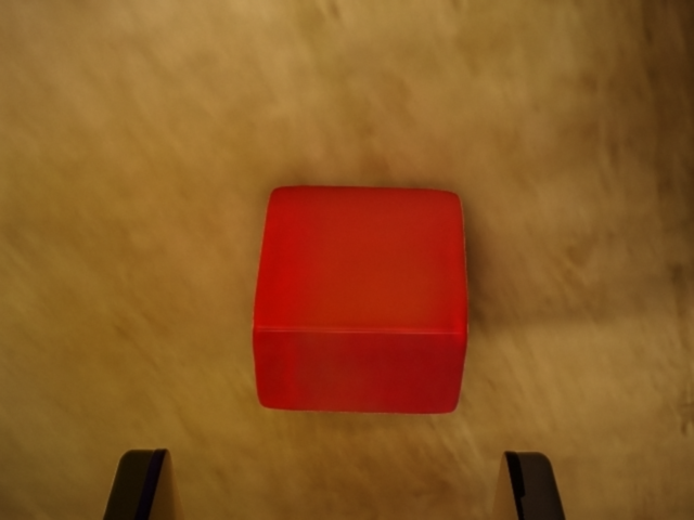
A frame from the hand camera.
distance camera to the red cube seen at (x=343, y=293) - 14.2 centimeters
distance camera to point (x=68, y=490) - 22.1 centimeters
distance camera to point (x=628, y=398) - 19.7 centimeters
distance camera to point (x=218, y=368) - 19.1 centimeters
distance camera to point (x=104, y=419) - 20.3 centimeters
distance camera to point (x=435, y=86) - 14.6 centimeters
